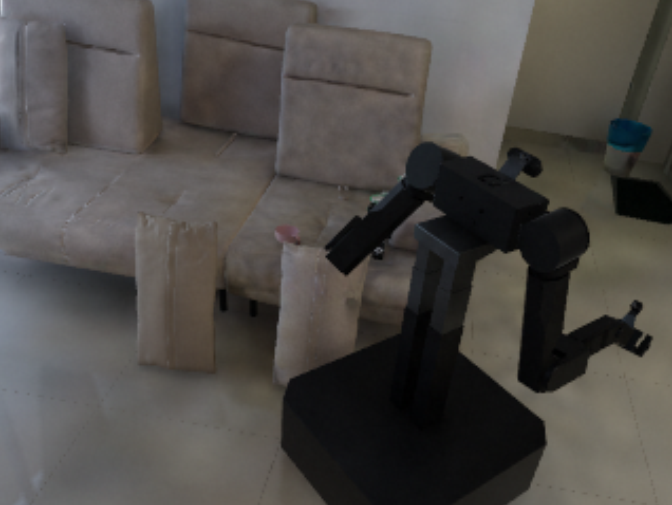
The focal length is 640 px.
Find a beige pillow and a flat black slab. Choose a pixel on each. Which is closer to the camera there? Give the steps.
Beige pillow: at (184, 275), depth ~ 211.9 cm
Flat black slab: at (622, 212), depth ~ 364.8 cm
Depths: 211.9 < 364.8
Closer to the camera: beige pillow
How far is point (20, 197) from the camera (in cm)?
235.2
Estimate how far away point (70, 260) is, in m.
2.293
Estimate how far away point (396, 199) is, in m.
1.692
